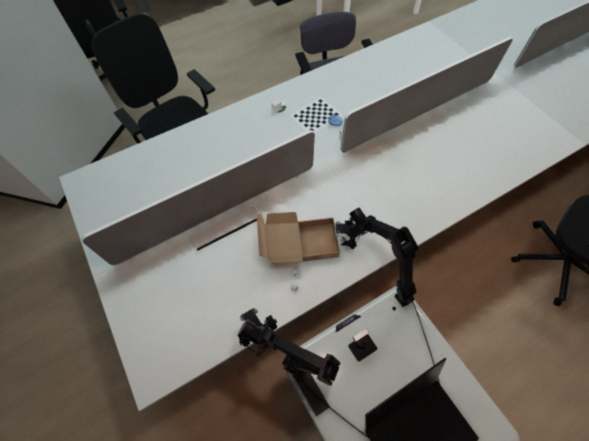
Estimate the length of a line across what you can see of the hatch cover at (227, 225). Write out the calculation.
True span ~ 36.6 cm
Edge pixels: (194, 242), (255, 212)
Span in the image = sqrt((255 - 194)**2 + (242 - 212)**2) = 68 px
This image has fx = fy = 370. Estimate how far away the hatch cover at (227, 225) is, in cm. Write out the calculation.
Depth = focal length * true span / span in the image = 370 * 36.6 / 68 = 199.1 cm
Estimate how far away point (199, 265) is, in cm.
190.2
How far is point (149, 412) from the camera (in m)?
2.248
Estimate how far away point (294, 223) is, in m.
1.935
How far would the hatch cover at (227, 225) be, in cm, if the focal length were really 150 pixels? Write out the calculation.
Depth = focal length * true span / span in the image = 150 * 36.6 / 68 = 80.7 cm
